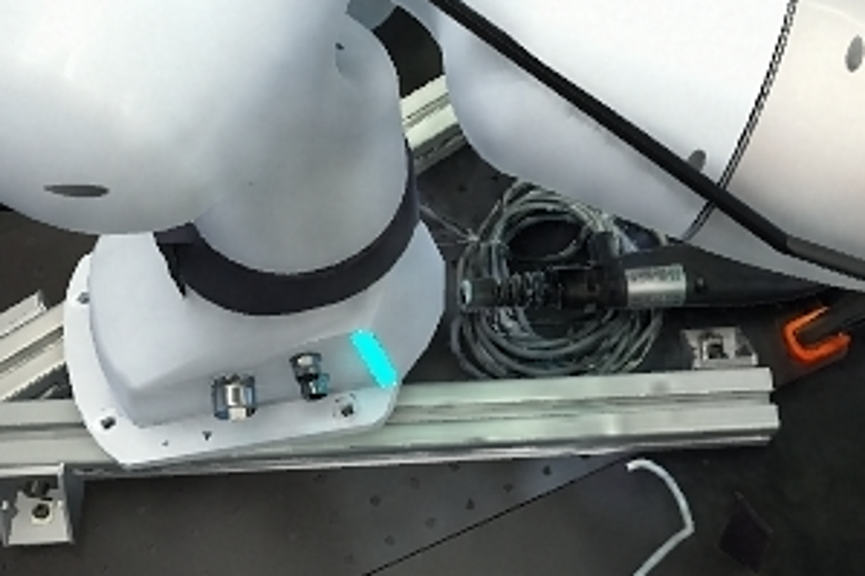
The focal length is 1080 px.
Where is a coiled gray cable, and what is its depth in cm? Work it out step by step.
Location: (559, 360)
Edges: (451, 342), (650, 342)
Apparent size = 650 - 451 = 199 px
Real size: about 12.8 cm
Distance = focal length * real size / apparent size = 1080 * 12.8 / 199 = 69.5 cm
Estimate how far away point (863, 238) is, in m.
0.350
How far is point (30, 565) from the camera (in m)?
0.619
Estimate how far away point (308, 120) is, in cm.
37.6
